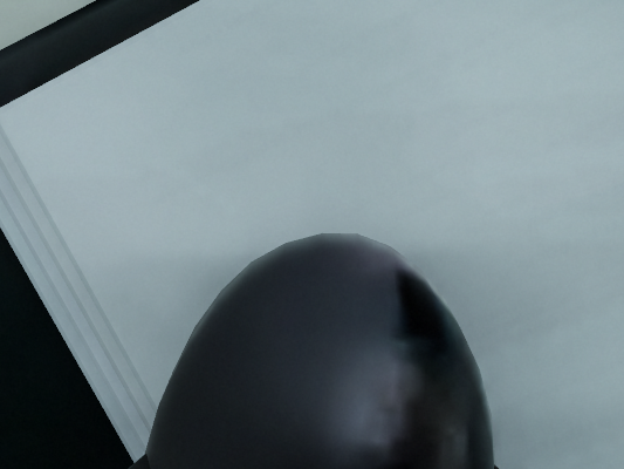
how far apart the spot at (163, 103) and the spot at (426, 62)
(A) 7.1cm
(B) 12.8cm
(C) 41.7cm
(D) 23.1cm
A
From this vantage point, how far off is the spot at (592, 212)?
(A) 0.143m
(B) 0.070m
A
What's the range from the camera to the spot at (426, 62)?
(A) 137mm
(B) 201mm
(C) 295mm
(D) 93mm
A
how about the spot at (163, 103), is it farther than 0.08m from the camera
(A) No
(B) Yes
B
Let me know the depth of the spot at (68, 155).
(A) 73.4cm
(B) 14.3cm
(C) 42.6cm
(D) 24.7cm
B
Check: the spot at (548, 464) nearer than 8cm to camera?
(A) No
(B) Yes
A
